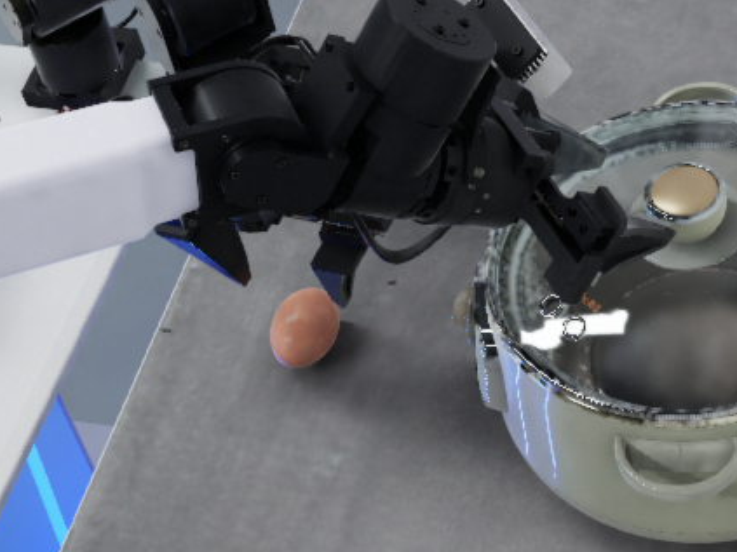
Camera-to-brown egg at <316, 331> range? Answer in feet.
approx. 4.4 ft
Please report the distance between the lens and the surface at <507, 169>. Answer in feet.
approx. 3.5 ft
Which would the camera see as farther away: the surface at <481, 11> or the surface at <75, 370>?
the surface at <75, 370>
